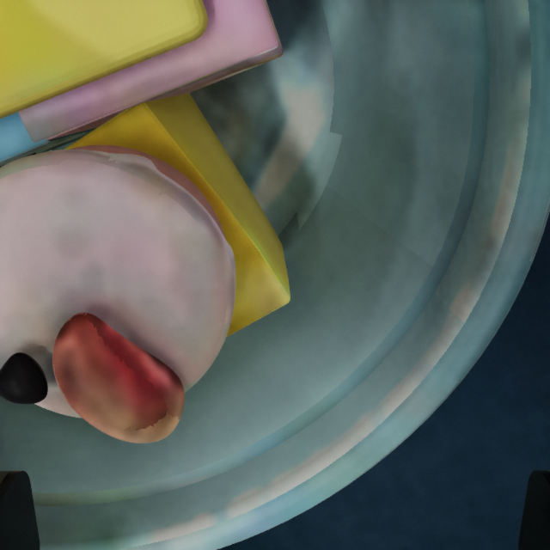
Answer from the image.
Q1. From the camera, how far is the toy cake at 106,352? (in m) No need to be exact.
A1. 0.13 m

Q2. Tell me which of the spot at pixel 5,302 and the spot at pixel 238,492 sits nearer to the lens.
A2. the spot at pixel 5,302

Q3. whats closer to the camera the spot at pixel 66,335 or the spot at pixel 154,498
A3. the spot at pixel 66,335

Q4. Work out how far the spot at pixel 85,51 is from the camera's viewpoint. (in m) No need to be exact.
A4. 0.14 m

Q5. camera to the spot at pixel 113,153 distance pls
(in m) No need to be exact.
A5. 0.14 m

